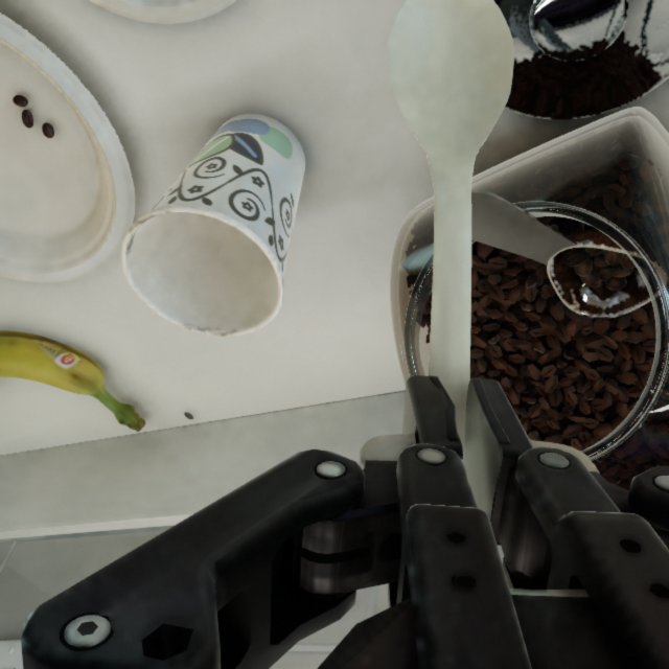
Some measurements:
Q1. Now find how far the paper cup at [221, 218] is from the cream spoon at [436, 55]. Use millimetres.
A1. 170 millimeters

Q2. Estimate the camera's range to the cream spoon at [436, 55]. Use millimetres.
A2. 198 millimeters

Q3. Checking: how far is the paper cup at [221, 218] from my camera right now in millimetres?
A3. 345 millimeters

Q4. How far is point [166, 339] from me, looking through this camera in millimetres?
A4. 605 millimeters

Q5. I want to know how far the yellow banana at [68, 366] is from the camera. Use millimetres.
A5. 622 millimeters

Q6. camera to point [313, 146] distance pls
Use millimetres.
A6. 442 millimeters

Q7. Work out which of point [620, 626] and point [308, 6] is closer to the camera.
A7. point [620, 626]

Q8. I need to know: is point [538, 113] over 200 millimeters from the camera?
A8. yep

